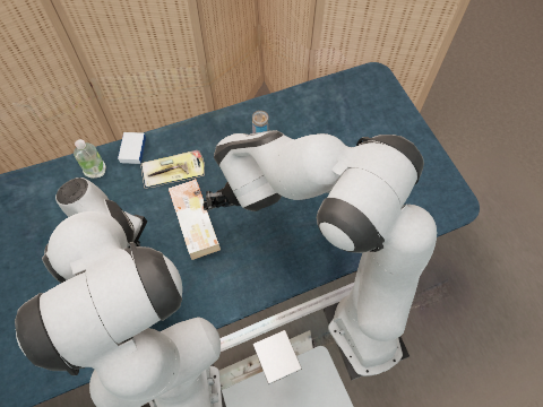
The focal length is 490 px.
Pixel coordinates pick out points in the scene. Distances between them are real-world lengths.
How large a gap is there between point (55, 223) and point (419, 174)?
113.6 cm

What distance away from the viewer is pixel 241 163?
1.077m

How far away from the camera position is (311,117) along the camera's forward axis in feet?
5.510

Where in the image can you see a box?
(207, 244)

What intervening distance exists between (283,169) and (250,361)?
4.302 ft

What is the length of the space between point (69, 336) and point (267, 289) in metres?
0.807

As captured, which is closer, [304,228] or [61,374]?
[61,374]

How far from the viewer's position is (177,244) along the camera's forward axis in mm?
1463

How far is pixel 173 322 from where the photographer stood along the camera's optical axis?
4.456ft

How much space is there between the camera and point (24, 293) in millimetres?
1395

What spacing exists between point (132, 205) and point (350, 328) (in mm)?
756

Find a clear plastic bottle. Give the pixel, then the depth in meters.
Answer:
(86,159), 1.468 meters

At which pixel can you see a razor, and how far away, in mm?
(190, 164), 1584 mm

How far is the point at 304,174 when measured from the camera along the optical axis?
80.2 cm

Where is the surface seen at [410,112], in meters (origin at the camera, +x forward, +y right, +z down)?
(1.693, 0.491, -0.323)

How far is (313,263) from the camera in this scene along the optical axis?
143.7cm

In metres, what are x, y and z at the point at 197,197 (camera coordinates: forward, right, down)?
(1.477, -0.222, -0.019)

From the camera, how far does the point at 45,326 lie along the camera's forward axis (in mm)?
634

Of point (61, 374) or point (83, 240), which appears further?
point (61, 374)

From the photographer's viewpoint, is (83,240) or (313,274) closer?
(83,240)
